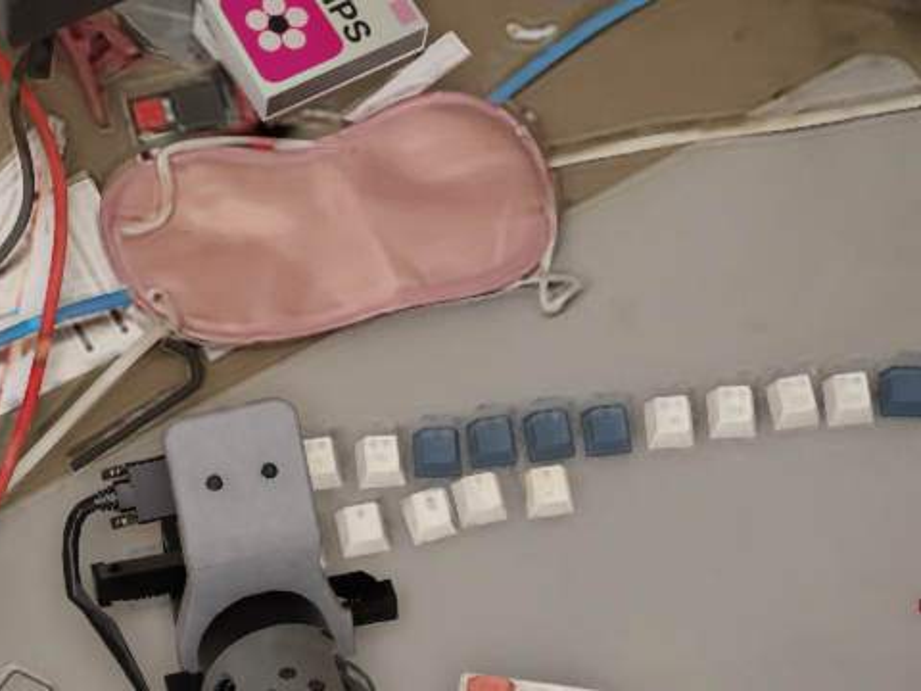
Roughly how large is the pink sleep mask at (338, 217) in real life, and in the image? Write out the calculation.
Physical size ~ 17.7 cm
Opposite edges: (105, 245), (554, 193)
Size in the image = sqrt((554 - 105)**2 + (245 - 193)**2) = 452 px
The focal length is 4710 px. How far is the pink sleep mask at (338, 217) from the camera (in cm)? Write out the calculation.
Distance = focal length * physical size / size in the image = 4710 * 17.7 / 452 = 184.4 cm
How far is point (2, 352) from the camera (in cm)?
181.9
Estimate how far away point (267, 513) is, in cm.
166.9
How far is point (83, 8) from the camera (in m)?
1.757
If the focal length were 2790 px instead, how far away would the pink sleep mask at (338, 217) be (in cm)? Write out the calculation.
Distance = focal length * physical size / size in the image = 2790 * 17.7 / 452 = 109.3 cm
